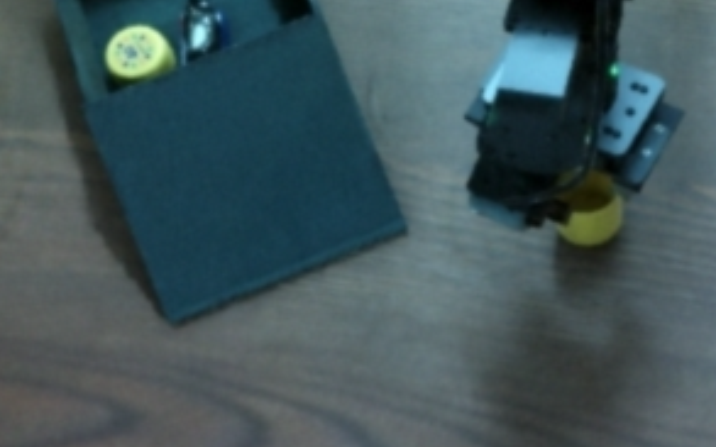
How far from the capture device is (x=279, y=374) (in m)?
0.99

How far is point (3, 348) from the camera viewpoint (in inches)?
41.42

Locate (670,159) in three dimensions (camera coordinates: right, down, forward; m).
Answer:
(0.245, -0.050, 0.999)

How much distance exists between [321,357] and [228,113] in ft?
0.68

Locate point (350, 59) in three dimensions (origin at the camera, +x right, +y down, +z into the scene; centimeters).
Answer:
(-0.5, -13.8, 110.1)

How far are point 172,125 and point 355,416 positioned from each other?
271 millimetres

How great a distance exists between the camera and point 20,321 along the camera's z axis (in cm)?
105.9

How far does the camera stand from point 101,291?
105.5cm

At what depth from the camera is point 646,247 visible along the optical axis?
97.2 cm

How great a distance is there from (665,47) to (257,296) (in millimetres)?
387

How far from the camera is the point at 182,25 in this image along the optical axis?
1.11 metres

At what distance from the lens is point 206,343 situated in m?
1.02

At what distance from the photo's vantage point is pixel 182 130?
103.0cm

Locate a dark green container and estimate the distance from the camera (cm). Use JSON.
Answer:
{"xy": [260, 189], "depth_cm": 102.5}
